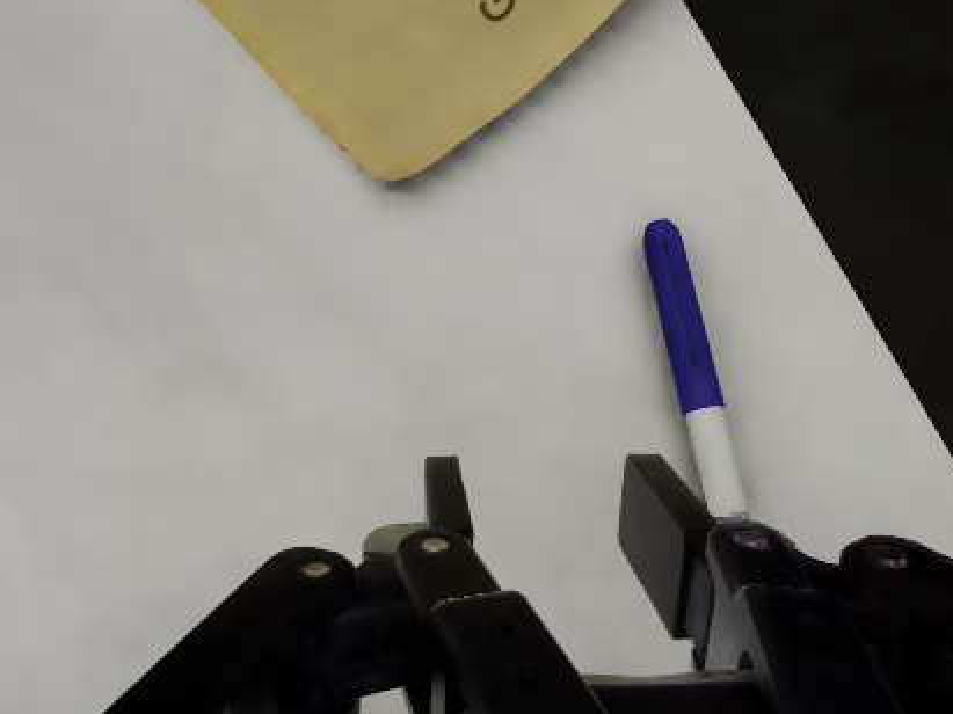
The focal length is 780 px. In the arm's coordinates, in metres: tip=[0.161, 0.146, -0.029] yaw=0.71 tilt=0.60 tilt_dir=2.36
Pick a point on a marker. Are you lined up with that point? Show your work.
Marker: pixel (731, 494)
Where the gripper would land if it went straight down: (510, 531)
Offset right in the picture ≈ 0.064 m
Offset up in the picture ≈ 0.008 m
Picture right, in the arm's axes = (cos(yaw), sin(yaw)) = (cos(0.71), sin(0.71)) = (0.758, 0.652)
Picture up, in the arm's axes = (-sin(yaw), cos(yaw)) = (-0.652, 0.758)
Move = offset right * picture right + offset up * picture up = 0.064 * (0.758, 0.652) + 0.008 * (-0.652, 0.758) = (0.043, 0.048) m
New position = tip + move = (0.161, 0.146) + (0.043, 0.048) = (0.204, 0.194) m
Distance to move = sqrt(0.043^2 + 0.048^2) = 0.064 m
Lined up (within 0.02 m)? 0.064 >= 0.02, so no
